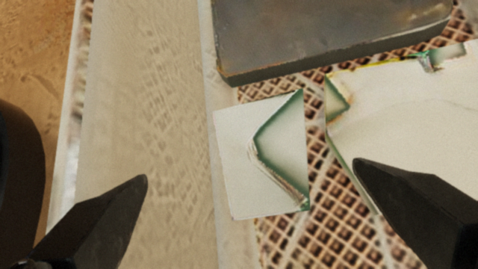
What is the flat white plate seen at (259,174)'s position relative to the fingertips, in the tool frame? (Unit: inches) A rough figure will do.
right by 1 inch, down by 3 inches, forward by 5 inches
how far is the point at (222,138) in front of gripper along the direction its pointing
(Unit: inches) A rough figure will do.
about 6 inches
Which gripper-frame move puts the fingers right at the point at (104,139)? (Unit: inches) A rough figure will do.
left by 3 inches, up by 0 inches, forward by 1 inch
